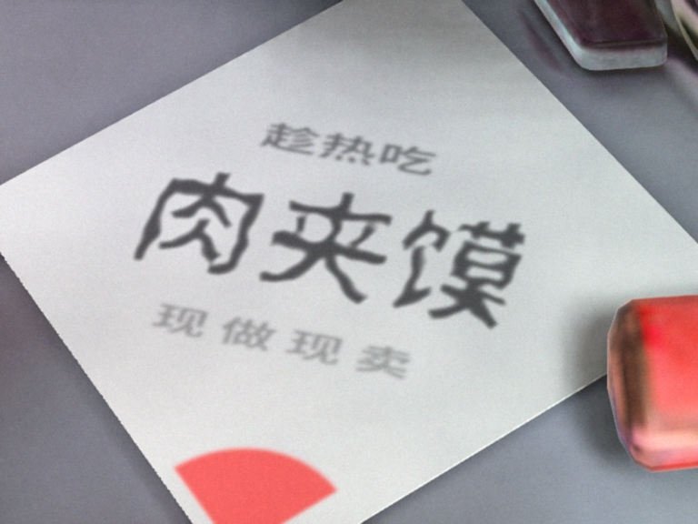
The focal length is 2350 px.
(1) How far does point (473, 176) lie from the point of view of this shot (inches)? Format: JSON
Solution: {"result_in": 20.2}
(2) Does point (509, 86) lie beyond 10 inches of the camera? Format: JSON
Solution: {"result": true}
(3) Which lies at the greater depth: point (548, 391) or point (254, 3)? Format: JSON
Solution: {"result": "point (254, 3)"}
(4) Along the viewing direction, how far away is point (229, 97) (inches)? Format: JSON
Solution: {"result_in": 21.0}
